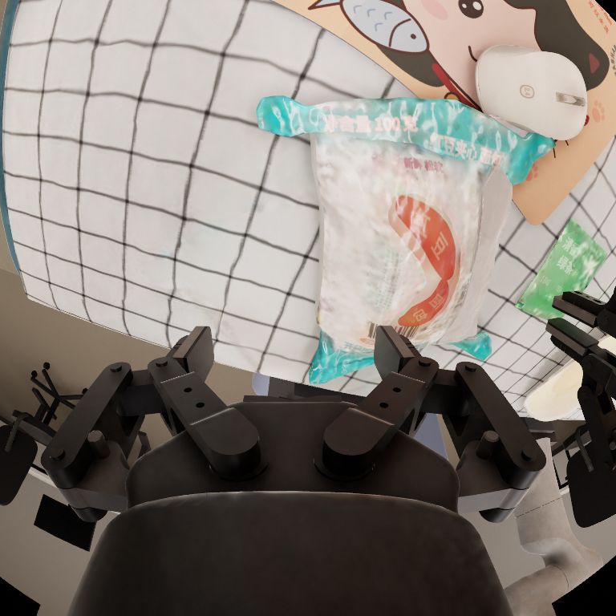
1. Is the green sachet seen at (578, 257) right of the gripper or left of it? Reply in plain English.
Going by the photo, right.
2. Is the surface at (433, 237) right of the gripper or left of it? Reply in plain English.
Going by the photo, right.
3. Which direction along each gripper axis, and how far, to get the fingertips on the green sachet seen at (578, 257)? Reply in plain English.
Shift 0.262 m right, 0.052 m up and 0.044 m forward.
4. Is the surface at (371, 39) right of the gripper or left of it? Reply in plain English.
Going by the photo, right.
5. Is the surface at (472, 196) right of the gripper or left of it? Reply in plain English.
Going by the photo, right.
